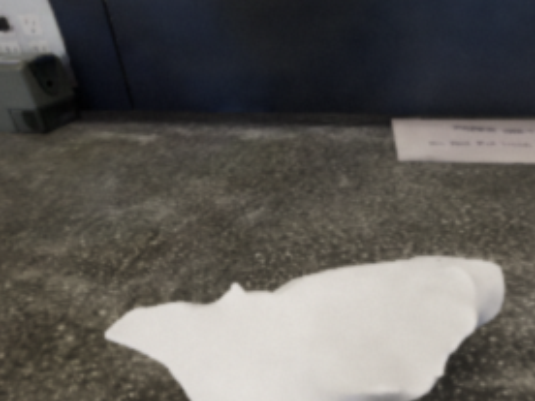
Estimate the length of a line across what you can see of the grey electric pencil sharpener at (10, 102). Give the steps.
Real size ≈ 11.4 cm
Opposite edges: (10, 52), (10, 133)
Size in the image = 133 − 52 = 81 px
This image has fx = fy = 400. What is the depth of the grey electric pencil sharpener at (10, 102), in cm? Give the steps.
Distance = focal length × real size ÷ size in the image = 400 × 11.4 ÷ 81 = 56.3 cm
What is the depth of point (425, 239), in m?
0.323
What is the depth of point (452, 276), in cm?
15.1
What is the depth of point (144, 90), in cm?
62.9
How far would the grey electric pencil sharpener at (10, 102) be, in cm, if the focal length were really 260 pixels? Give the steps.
Distance = focal length × real size ÷ size in the image = 260 × 11.4 ÷ 81 = 36.6 cm
